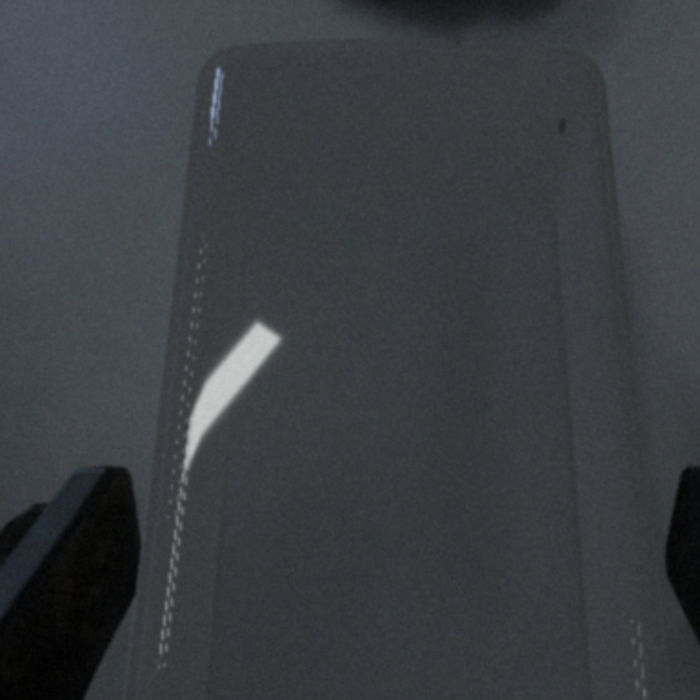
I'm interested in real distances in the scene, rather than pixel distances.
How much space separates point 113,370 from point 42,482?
0.031 m

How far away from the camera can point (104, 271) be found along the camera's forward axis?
19.5cm

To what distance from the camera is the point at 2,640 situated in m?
0.077

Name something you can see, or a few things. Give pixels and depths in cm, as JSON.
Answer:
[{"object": "translucent cover", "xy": [413, 686], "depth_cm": 9.6}]

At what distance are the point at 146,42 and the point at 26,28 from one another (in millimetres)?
37

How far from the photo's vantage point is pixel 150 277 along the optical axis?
0.634ft

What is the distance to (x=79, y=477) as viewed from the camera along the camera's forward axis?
0.105 m

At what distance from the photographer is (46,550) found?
0.296 ft

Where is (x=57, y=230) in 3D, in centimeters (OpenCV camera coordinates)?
(-7.8, -3.2, 20.0)

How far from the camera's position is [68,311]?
0.191 meters

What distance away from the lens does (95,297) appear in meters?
0.192

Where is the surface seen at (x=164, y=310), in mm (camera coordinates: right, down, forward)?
(-47, -10, 190)

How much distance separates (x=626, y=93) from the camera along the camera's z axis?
204 mm

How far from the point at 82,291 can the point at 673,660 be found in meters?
0.169
